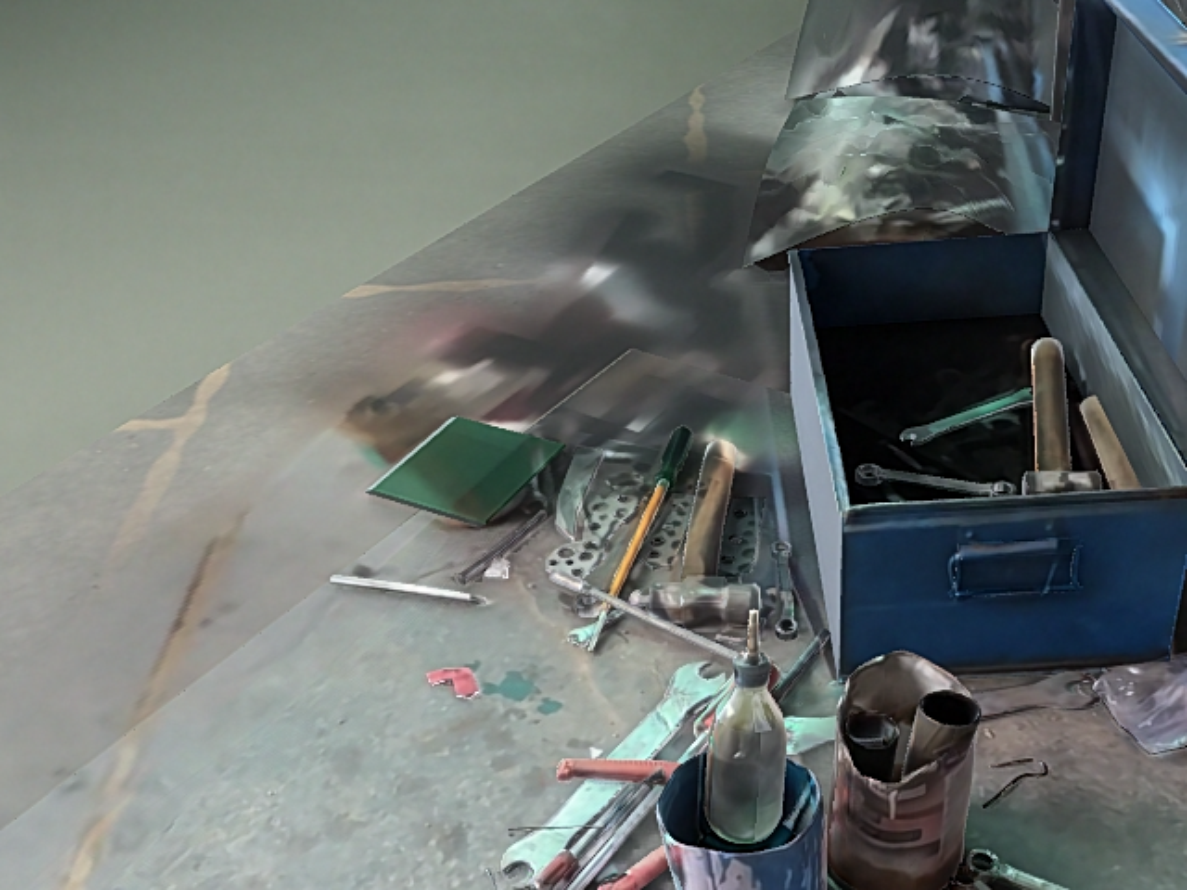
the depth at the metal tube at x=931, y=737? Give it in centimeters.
93.5 cm
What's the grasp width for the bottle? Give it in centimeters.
4.9 cm
